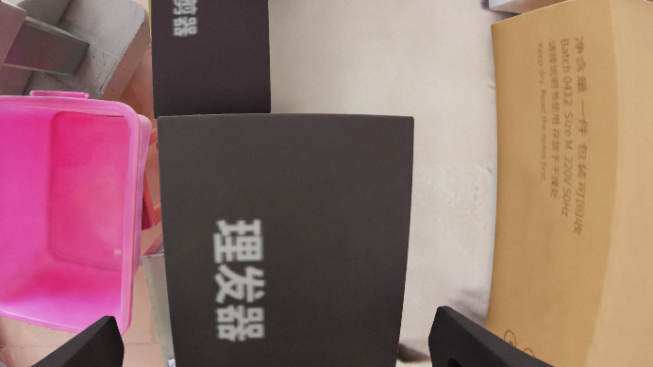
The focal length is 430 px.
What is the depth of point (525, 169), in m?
0.24
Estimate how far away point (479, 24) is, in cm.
25.2
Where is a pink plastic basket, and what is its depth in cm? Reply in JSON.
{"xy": [52, 217], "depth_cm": 115.9}
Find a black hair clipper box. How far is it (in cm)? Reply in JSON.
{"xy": [307, 291], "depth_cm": 10.5}
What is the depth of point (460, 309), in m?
0.31
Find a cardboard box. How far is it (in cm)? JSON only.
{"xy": [573, 90], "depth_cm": 18.1}
